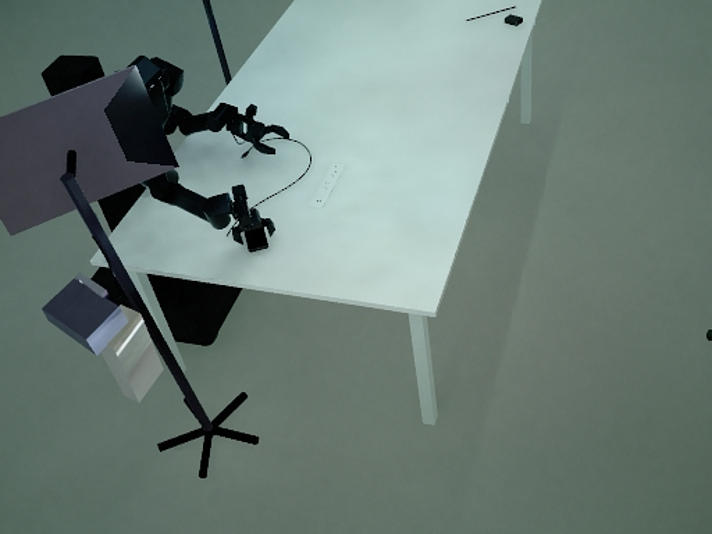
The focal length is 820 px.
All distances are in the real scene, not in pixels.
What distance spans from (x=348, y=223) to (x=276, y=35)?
1.679 meters

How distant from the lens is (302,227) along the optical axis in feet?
10.357

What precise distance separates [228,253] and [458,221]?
87.2cm

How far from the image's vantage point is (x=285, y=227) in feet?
10.402

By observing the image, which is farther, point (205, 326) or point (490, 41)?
point (490, 41)

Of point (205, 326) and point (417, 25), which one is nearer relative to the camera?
point (205, 326)

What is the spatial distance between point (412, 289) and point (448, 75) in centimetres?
141.9

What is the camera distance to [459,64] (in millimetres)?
3892

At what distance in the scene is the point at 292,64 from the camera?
4.112 meters

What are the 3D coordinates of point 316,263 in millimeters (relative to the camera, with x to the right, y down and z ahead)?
(-145, -13, 2993)

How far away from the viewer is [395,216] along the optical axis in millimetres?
3130

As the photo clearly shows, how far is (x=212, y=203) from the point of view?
9.254ft

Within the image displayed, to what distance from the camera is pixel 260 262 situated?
304.0 cm

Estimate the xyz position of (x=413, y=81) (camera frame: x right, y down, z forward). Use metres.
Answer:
(0.270, -0.870, 3.837)

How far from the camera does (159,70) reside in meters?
3.089

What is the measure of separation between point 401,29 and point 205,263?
1851 mm

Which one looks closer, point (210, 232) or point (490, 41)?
point (210, 232)
